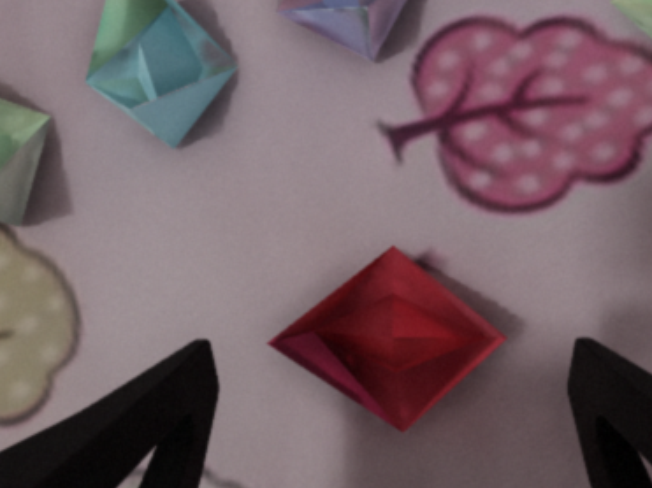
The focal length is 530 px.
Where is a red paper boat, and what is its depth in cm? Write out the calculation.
Position in the image: (387, 350)
Opposite edges: (330, 294), (449, 391)
Span in pixels = √((449 − 330)² + (391 − 294)²) = 154 px
True span ≈ 4.3 cm
Depth = focal length × true span ÷ span in pixels = 530 × 4.3 ÷ 154 = 14.8 cm
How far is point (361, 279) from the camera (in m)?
0.164
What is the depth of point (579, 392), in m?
0.104
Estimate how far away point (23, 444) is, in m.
0.068
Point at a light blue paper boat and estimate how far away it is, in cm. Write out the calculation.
Position in the image: (134, 67)
Opposite edges: (102, 12), (212, 98)
Span in pixels = √((212 − 102)² + (98 − 12)²) = 140 px
True span ≈ 4.3 cm
Depth = focal length × true span ÷ span in pixels = 530 × 4.3 ÷ 140 = 16.3 cm
